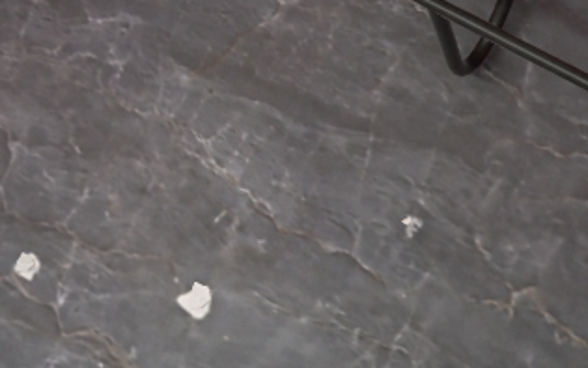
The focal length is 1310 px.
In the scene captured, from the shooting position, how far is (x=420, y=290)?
1.096ft

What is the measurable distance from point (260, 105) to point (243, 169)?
19 mm

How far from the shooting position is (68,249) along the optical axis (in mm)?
354

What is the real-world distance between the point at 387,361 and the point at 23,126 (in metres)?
0.125

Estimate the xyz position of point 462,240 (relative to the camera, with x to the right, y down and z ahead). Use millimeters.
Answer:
(43, 14, 338)

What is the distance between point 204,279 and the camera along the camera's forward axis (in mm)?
345

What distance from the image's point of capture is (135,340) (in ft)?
1.117

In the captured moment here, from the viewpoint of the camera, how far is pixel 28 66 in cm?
38.0

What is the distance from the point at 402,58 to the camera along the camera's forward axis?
36.2cm

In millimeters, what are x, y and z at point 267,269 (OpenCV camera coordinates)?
(-7, 22, 343)

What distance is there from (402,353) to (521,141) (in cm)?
6.6

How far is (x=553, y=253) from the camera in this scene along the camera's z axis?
0.332m

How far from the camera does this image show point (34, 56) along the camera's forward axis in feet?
1.251

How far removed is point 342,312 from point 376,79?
67 mm

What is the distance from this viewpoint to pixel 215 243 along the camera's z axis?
0.348 metres

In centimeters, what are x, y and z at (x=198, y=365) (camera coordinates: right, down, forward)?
(-2.4, 4.6, 33.5)
